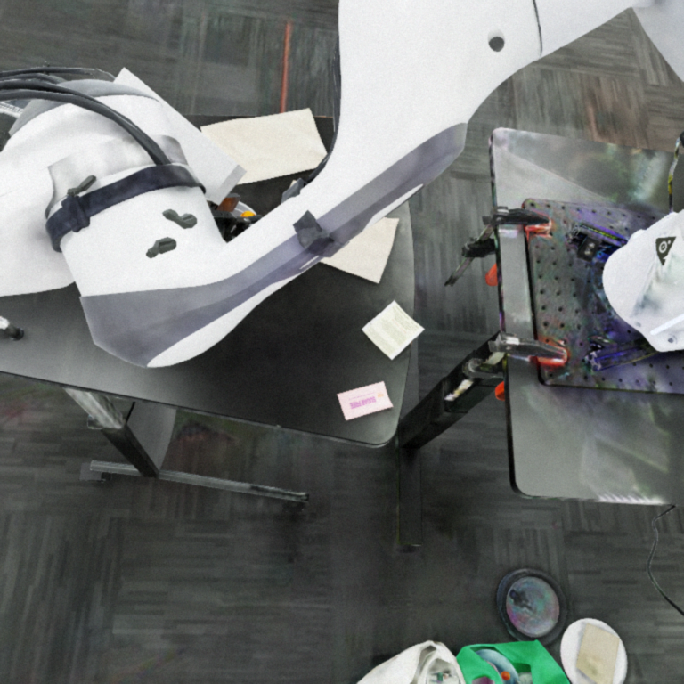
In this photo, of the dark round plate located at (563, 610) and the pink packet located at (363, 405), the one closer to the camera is the pink packet.
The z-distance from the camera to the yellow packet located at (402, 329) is 78.4 cm.
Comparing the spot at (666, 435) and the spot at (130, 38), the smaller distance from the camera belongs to the spot at (666, 435).
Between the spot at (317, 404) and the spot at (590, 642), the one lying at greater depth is the spot at (590, 642).
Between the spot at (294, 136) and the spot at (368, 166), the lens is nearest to the spot at (368, 166).
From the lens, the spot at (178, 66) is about 215.6 cm away.
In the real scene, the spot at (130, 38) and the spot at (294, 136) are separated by 168.2 cm, point to point.
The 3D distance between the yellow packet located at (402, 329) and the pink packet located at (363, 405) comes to 11.8 cm.
